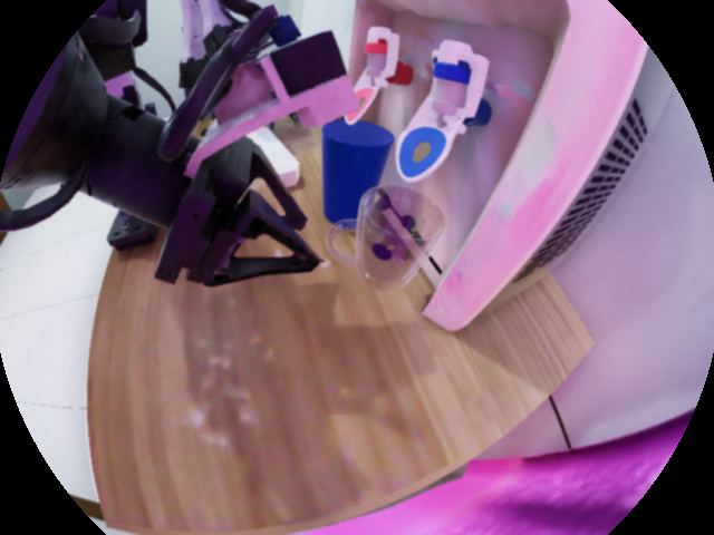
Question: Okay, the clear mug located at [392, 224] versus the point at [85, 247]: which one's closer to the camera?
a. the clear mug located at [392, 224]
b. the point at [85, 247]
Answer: a

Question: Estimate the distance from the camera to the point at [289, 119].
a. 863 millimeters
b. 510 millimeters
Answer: b

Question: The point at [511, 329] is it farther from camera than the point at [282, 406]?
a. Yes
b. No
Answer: a

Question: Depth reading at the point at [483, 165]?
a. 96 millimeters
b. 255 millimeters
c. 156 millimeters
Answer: c

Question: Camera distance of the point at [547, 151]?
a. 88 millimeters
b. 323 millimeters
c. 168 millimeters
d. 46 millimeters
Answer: a

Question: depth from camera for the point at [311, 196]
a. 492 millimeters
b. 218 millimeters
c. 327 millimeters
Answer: c

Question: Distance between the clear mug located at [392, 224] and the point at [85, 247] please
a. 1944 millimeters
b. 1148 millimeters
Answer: a

